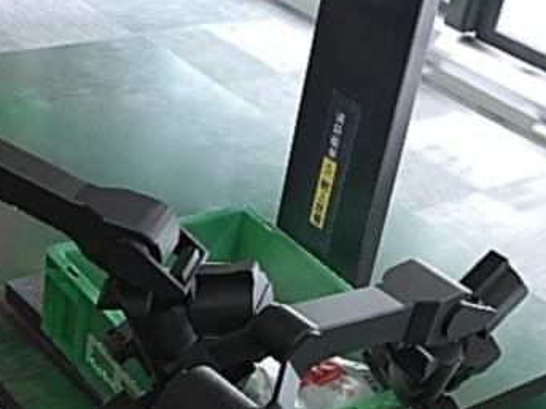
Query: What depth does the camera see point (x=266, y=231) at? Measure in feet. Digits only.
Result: 4.9
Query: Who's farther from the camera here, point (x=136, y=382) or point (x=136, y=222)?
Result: point (x=136, y=382)
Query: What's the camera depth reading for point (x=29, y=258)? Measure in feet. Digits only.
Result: 5.3
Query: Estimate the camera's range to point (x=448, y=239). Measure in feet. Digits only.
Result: 6.1
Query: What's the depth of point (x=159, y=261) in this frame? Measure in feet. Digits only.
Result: 3.3
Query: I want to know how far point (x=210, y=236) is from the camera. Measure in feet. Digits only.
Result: 4.9
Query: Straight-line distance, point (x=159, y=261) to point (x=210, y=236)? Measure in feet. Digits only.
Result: 1.6
